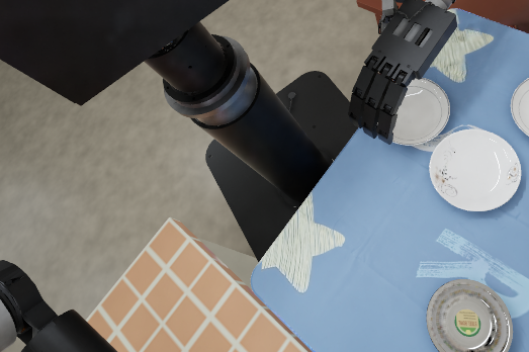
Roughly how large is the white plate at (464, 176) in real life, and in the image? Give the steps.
True size ≈ 17.1 cm
Edges: (474, 129), (474, 211)
Size in pixels = 211 − 129 = 82 px
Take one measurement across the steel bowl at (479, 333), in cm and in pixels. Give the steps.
True size ≈ 14.1 cm
Edges: (425, 321), (511, 321)
Size in pixels = 511 − 425 = 86 px
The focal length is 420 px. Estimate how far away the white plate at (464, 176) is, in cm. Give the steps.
Distance = focal length × true size ÷ size in pixels = 420 × 17.1 ÷ 82 = 87.6 cm
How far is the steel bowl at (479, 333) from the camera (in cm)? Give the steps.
Distance = focal length × true size ÷ size in pixels = 420 × 14.1 ÷ 86 = 68.9 cm
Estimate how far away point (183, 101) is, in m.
0.748
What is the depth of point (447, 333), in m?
0.753
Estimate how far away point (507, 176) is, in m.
0.831
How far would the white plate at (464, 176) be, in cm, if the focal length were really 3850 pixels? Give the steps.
Distance = focal length × true size ÷ size in pixels = 3850 × 17.1 ÷ 82 = 802.9 cm
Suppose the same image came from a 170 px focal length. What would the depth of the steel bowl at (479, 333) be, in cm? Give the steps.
Distance = focal length × true size ÷ size in pixels = 170 × 14.1 ÷ 86 = 27.9 cm
